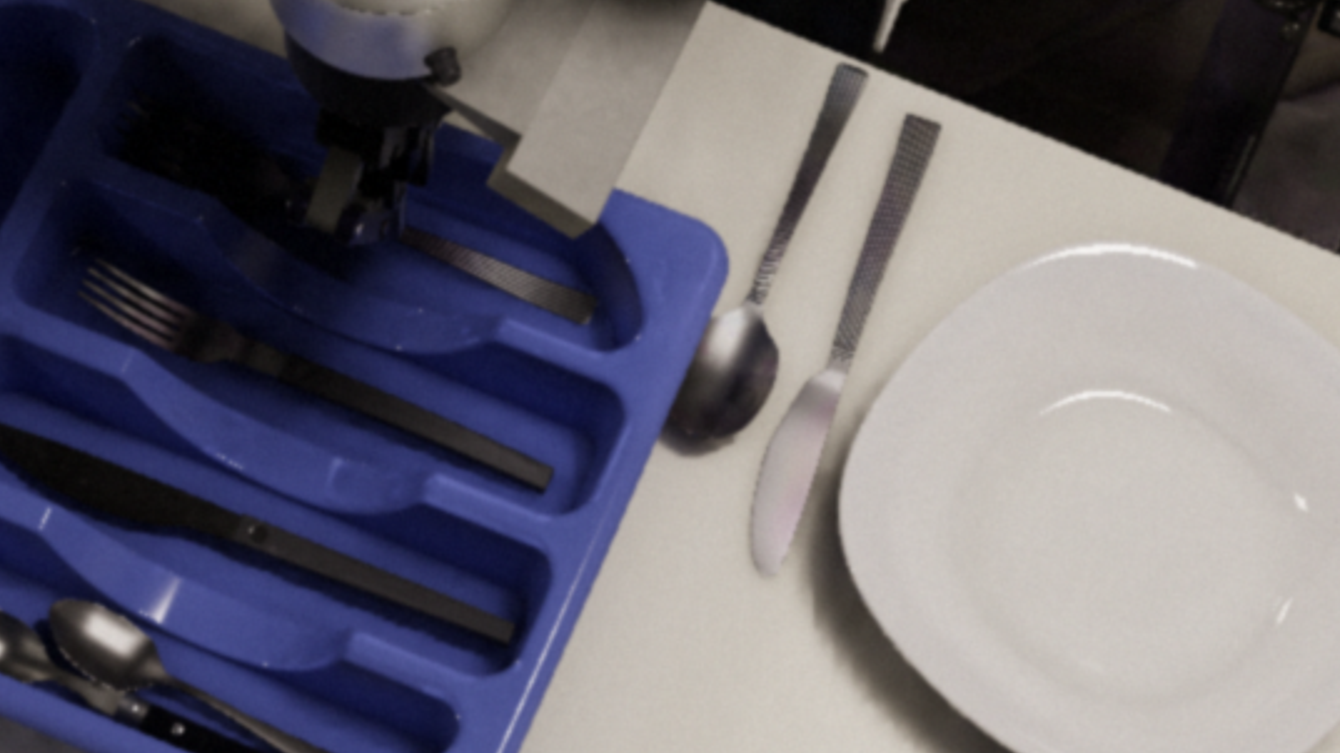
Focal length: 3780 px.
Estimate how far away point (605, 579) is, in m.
1.44
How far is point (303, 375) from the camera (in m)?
1.45
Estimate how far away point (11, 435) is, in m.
1.44
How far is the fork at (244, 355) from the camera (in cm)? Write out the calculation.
Actual span ≈ 19.6 cm
Endpoints: (82, 281), (543, 492)
Span in pixels = √((543 − 82)² + (492 − 281)²) = 507 px
Distance from the camera = focal length × actual span / span in pixels = 3780 × 19.6 / 507 = 146.1 cm
